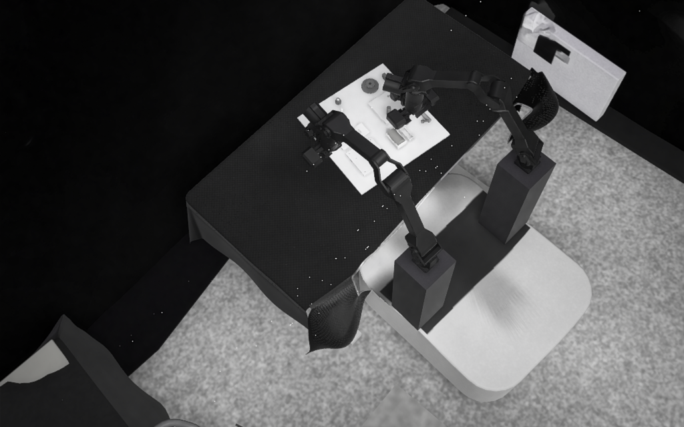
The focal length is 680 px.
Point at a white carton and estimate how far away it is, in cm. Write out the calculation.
Pixel: (585, 76)
Edge pixels: (518, 32), (612, 97)
Size in pixels = sqrt((612 - 518)**2 + (97 - 32)**2) = 114 px
Physical size ~ 53.7 cm
Depth = focal length * physical size / size in pixels = 680 * 53.7 / 114 = 320.3 cm
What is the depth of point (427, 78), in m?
2.055
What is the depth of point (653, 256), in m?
2.974
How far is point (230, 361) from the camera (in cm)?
287.0
